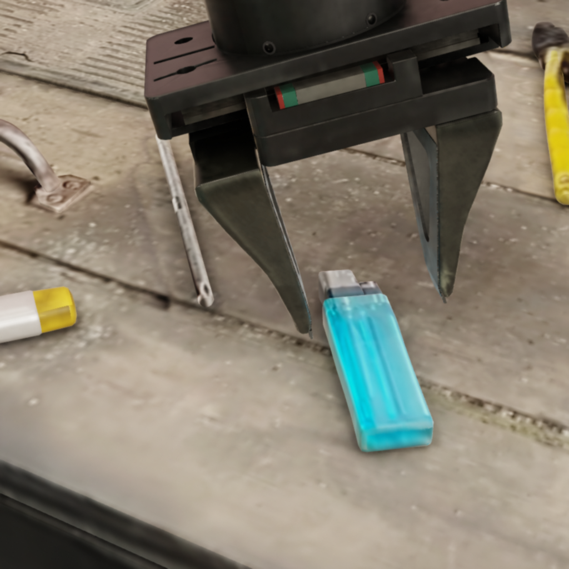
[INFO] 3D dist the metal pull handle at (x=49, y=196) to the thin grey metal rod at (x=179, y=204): 6 cm
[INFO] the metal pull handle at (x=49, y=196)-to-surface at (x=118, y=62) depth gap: 10 cm
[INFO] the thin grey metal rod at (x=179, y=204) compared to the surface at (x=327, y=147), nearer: the surface at (x=327, y=147)
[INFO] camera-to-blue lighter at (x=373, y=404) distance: 31 cm
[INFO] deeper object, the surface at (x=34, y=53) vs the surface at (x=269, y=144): the surface at (x=34, y=53)
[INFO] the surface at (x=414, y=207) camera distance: 34 cm
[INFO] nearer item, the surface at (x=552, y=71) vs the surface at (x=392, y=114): the surface at (x=392, y=114)
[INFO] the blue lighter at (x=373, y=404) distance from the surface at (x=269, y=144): 9 cm
